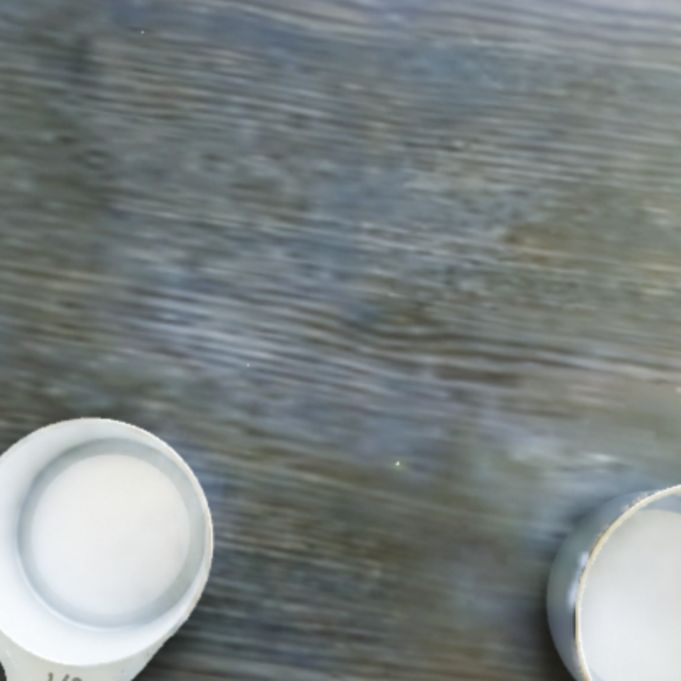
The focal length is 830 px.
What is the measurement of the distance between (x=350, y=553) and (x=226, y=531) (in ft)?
0.122

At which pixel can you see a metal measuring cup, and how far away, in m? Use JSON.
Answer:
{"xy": [111, 559], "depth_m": 0.234}

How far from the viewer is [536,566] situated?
0.244 meters

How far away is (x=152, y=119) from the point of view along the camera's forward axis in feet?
0.843

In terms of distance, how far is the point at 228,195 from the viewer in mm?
255

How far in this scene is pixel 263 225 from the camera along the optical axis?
254 mm

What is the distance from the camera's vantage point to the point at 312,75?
26.3 centimetres

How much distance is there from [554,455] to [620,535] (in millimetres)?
30

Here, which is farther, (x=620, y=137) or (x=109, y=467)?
(x=620, y=137)

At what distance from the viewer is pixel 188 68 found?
0.260 meters

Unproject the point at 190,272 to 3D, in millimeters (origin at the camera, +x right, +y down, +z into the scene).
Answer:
(-46, -20, 251)

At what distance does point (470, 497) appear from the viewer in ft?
0.807

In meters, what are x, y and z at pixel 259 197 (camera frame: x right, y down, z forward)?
(-0.025, -0.044, 0.256)

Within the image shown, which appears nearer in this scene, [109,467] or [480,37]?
[109,467]

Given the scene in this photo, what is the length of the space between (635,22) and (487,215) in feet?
0.258

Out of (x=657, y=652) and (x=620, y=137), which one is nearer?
(x=657, y=652)

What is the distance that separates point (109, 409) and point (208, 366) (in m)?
0.032

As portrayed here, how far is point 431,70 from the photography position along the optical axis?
26.6 centimetres
